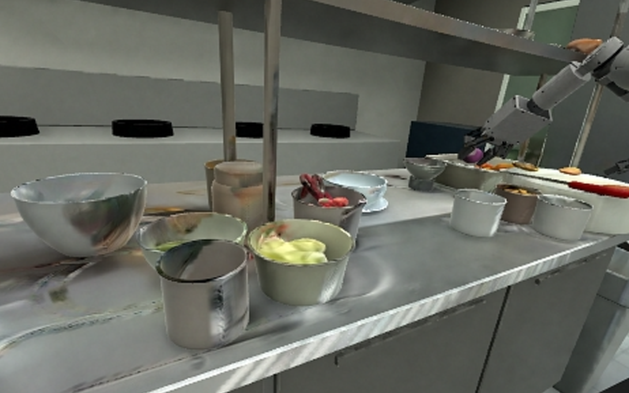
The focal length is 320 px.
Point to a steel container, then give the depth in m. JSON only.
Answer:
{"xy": [191, 268], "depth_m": 0.454}

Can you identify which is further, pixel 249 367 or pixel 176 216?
pixel 176 216

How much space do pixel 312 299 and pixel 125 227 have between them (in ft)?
1.229

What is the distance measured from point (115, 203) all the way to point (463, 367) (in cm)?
85.1

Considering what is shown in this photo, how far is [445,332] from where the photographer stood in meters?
0.668

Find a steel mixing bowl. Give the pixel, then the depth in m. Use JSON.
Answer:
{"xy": [67, 210], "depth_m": 0.516}

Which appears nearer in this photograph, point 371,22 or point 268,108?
point 268,108

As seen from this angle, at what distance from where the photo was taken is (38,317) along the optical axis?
43.1 centimetres

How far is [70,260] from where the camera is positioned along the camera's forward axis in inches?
22.55

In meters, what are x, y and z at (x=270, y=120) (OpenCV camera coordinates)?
(-0.073, -0.127, 0.549)

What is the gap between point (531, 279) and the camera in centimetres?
78.7

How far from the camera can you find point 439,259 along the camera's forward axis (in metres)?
0.650

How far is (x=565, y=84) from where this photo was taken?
0.591 metres

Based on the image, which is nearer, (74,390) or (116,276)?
(74,390)

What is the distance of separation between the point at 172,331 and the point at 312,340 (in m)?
0.176

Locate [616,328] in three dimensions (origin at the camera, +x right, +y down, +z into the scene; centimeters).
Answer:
(111.9, 49.3, 111.0)

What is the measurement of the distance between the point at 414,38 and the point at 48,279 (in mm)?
844

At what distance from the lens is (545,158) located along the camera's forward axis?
233.9 cm

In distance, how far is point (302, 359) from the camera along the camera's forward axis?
1.369ft
